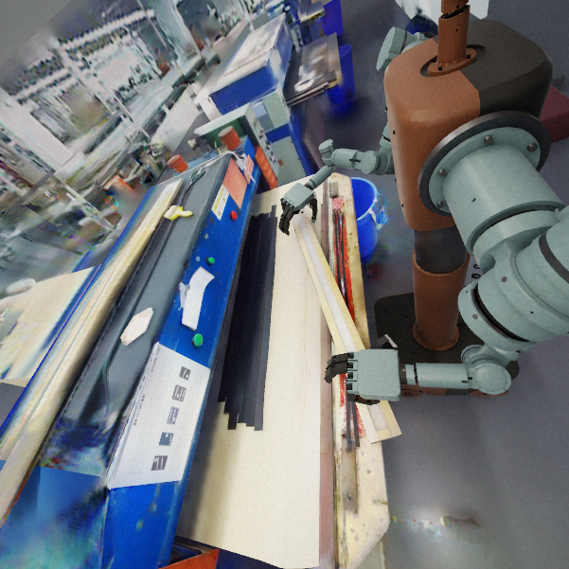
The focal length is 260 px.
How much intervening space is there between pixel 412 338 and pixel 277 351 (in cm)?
74.2

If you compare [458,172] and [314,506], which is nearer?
[458,172]

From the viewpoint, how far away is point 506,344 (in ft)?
0.97

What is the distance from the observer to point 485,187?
32.4 centimetres

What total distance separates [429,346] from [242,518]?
3.249ft

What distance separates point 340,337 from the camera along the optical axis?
792mm

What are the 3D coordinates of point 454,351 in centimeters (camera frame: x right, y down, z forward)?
(75.9, 29.9, 114.8)

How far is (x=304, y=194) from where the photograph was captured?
106.7 cm

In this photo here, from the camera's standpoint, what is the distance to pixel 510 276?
26.5 cm

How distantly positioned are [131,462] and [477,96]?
2.898ft

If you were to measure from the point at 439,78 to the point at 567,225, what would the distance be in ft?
1.08

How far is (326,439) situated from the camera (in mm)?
681

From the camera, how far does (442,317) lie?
95.8 cm

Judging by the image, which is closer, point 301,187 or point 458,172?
point 458,172

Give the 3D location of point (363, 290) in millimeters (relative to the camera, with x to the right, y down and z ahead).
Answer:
(275, 19, 902)

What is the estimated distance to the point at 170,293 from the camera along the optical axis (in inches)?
29.20

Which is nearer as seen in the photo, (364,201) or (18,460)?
(18,460)

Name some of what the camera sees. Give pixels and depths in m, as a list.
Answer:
- long black strip [266,337]: 0.930 m
